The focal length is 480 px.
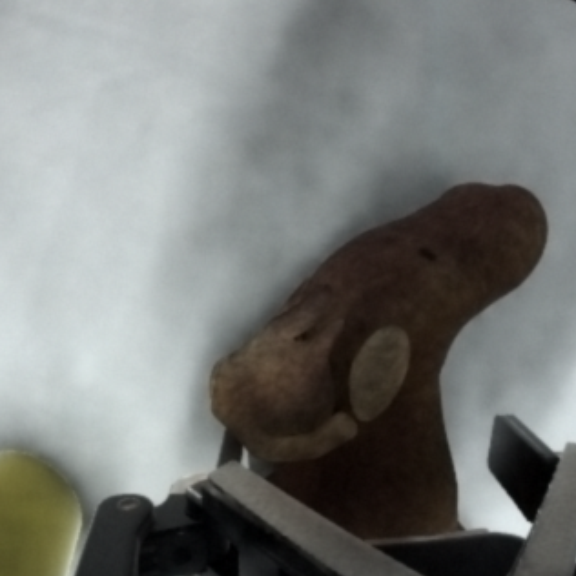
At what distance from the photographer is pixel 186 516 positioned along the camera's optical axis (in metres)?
0.10

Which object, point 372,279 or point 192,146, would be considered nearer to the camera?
point 372,279

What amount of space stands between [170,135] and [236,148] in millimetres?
24

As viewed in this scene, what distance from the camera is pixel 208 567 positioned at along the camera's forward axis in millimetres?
102

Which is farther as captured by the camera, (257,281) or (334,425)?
(257,281)

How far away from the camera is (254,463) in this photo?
7.23 inches

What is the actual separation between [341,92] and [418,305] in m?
0.09

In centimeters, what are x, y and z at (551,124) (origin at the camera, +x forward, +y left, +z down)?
(16.8, -10.6, -6.8)

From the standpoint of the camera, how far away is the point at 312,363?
12.9cm

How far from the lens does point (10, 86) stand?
156 millimetres

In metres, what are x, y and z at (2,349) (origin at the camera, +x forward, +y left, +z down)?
(0.171, 0.116, 0.023)

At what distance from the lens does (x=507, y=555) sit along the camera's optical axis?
0.08 meters

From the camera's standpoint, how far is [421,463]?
13.4cm

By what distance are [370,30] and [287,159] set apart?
2.35 inches

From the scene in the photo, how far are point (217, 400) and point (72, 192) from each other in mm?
95

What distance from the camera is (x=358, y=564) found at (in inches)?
2.76

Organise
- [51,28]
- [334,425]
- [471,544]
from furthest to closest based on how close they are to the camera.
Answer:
[51,28] > [334,425] > [471,544]
